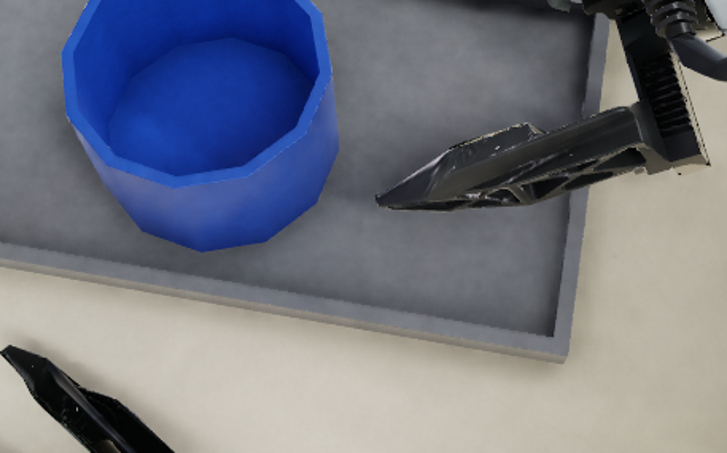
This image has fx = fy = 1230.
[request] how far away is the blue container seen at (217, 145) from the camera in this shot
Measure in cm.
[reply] Roughly 39.4 cm.
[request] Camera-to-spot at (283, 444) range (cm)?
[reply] Roughly 36.7 cm.
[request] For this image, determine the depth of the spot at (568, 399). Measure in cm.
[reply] Roughly 37.0 cm.
